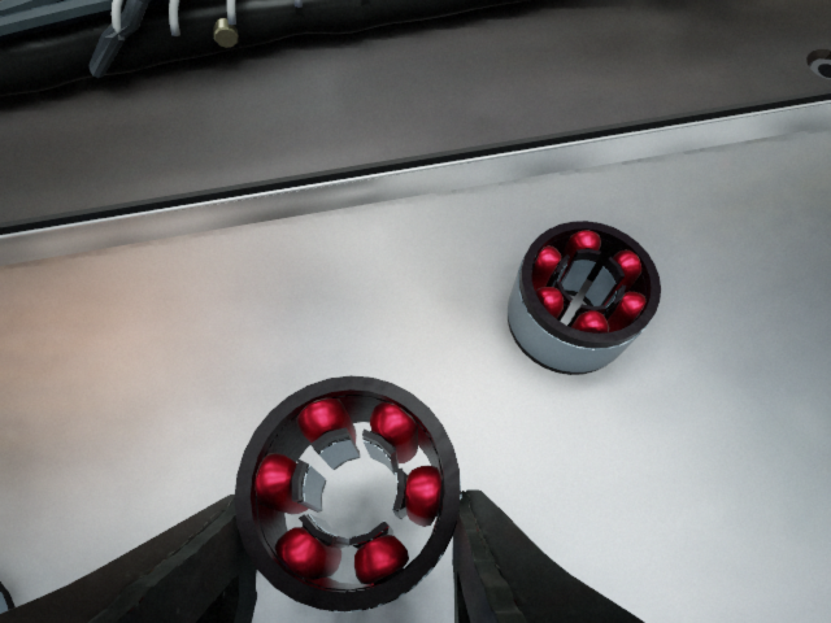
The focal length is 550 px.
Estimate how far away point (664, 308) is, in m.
0.163
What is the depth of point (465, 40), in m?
0.189
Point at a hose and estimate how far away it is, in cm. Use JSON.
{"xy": [101, 55], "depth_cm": 16.4}
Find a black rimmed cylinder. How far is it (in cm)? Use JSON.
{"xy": [266, 544], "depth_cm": 8.4}
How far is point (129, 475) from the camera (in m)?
0.142
